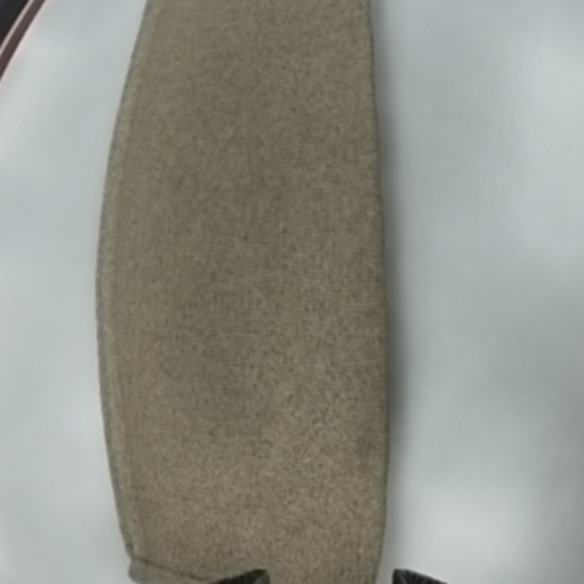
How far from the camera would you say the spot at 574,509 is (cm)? 13.1 centimetres
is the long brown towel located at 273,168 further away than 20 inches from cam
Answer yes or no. no
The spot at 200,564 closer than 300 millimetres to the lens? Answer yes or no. yes
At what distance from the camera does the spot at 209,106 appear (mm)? 188 millimetres
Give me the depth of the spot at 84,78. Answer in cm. 23.2 centimetres
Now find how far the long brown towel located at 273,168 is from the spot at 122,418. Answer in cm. 15.7 centimetres
